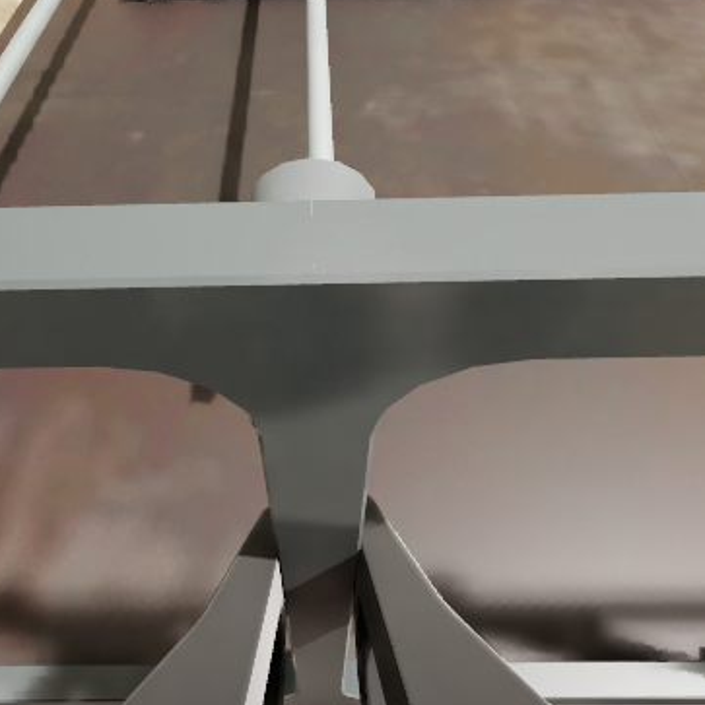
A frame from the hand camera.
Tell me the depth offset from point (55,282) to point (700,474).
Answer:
My estimate is 8.0 inches.
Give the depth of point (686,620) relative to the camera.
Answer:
That's 8.6 inches.
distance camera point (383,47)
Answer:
The camera is 16.6 inches from point (383,47).
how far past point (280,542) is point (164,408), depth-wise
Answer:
Point (164,408) sits 6.6 inches further back.
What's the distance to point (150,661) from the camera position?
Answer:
About 8.0 inches.
